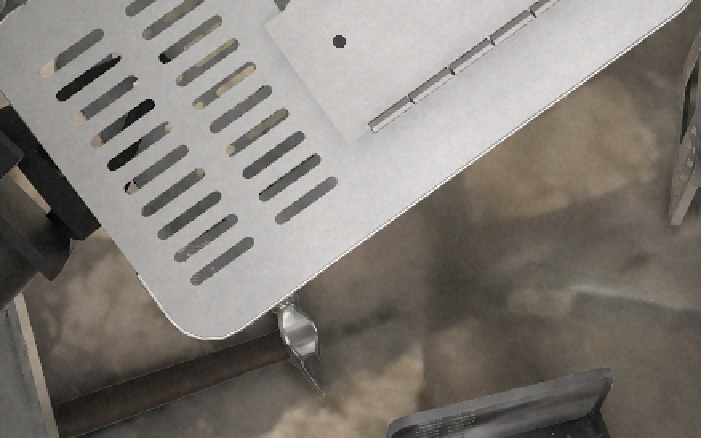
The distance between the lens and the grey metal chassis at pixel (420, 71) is 42.4 centimeters.
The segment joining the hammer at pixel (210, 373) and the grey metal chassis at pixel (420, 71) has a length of 84.8 centimeters.
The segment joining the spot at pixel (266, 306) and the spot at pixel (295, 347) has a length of 82.8 centimeters.
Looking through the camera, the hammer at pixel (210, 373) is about 124.3 centimeters away.
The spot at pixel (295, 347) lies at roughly 125.0 centimeters from the camera.
